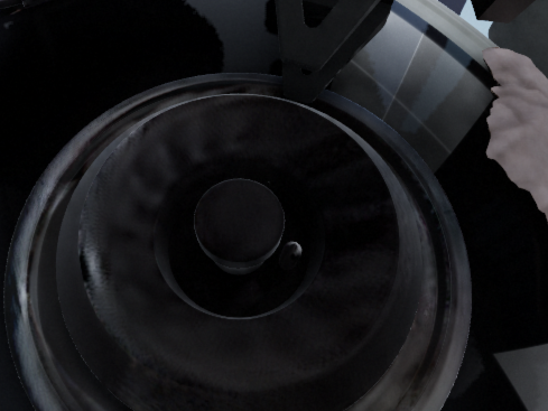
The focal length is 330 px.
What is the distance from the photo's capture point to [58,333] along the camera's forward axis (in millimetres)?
107

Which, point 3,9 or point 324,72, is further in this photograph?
point 3,9

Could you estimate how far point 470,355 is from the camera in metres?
0.12

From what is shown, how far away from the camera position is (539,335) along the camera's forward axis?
0.13 metres

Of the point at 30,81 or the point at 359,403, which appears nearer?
the point at 359,403

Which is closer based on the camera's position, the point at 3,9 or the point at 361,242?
the point at 361,242

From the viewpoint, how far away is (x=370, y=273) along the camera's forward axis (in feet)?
0.33

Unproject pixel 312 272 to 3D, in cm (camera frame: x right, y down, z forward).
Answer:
(1.3, 2.3, 11.5)

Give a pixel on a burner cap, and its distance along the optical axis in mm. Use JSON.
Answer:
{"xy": [245, 169], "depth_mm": 130}

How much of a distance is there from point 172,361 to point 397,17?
28.3 centimetres

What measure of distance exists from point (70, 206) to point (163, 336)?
64 mm

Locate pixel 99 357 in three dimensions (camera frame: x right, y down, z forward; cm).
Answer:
(-5.2, 4.7, 8.5)

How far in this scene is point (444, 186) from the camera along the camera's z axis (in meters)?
0.16

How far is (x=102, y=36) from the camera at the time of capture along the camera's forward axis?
194 millimetres

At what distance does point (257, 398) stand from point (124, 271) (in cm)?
5.5

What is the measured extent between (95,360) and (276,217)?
7.3cm

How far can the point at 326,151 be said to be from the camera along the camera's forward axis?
120 mm

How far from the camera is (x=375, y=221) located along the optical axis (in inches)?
4.22
